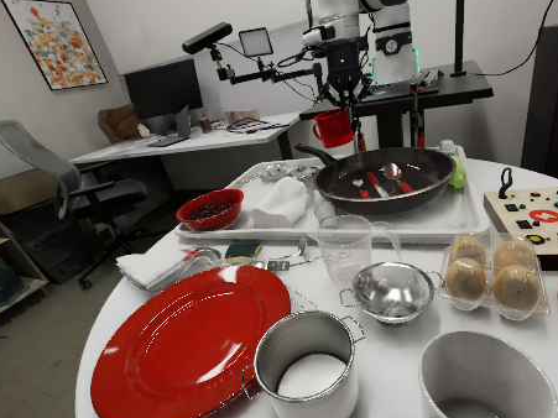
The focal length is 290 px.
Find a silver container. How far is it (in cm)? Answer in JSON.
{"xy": [319, 354], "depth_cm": 34.2}
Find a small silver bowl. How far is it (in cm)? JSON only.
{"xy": [396, 282], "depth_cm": 39.9}
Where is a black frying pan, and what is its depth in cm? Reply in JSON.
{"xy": [330, 182], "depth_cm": 75.3}
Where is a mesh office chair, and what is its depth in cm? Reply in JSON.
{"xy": [109, 199], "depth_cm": 182.0}
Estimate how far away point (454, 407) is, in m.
0.262
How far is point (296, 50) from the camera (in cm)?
201.4
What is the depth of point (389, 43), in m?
0.928
